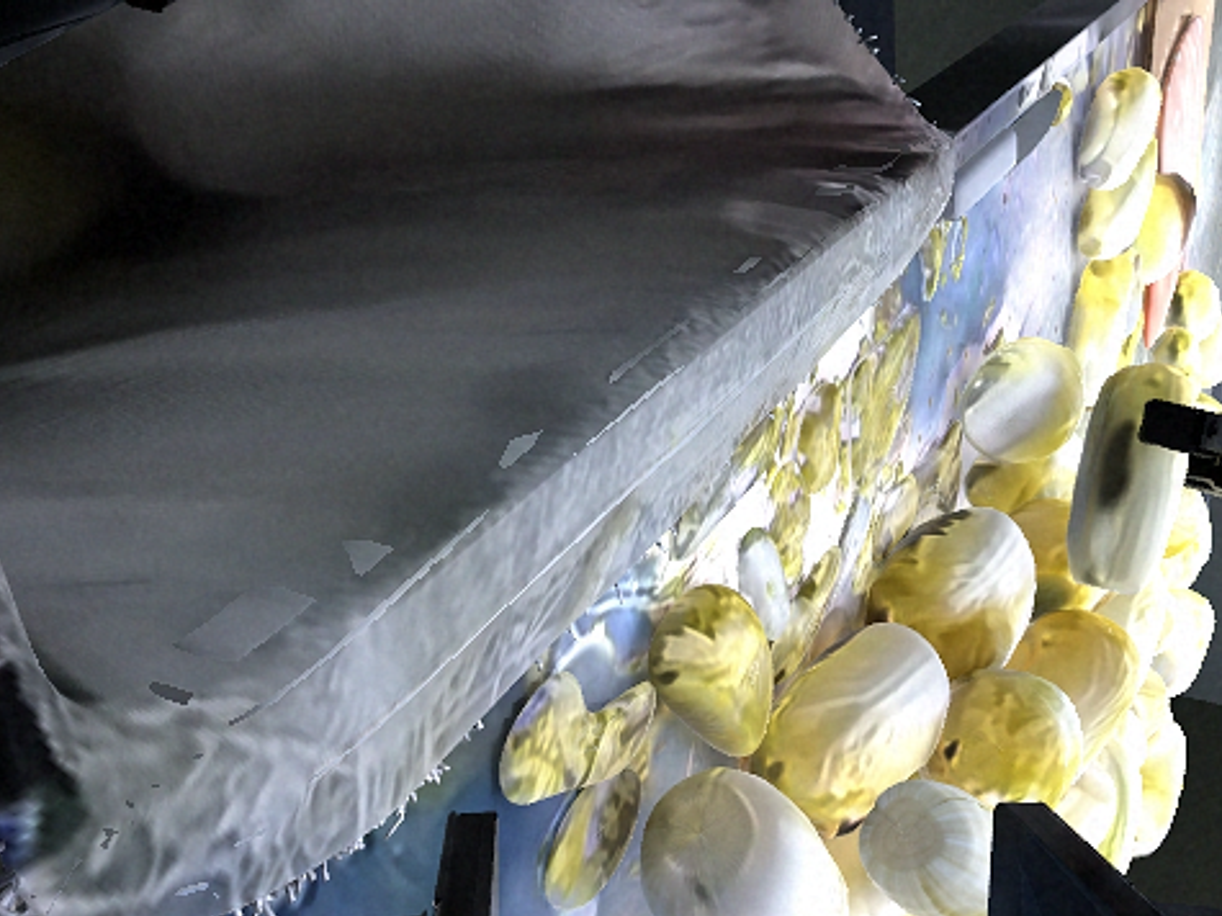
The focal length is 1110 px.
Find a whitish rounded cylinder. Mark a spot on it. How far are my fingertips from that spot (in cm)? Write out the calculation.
Where the fingertips would meet: pixel (737, 850), depth ≈ 16.6 cm
Whitish rounded cylinder: pixel (1107, 554), depth ≈ 54.4 cm
Forward = object depth - fingertip depth = 54.4 - 16.6 = 37.8 cm
Right of the fingertips ≈ 23.2 cm
Down from the fingertips ≈ -3.1 cm
Distance = √(forward² + right² + down²) = √(37.8² + 23.2² + (-3.1)²) = 44.5 cm
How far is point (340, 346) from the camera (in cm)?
41.9
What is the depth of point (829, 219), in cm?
45.2
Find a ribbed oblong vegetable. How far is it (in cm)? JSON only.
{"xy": [922, 837], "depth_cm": 47.7}
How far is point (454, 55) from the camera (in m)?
0.582
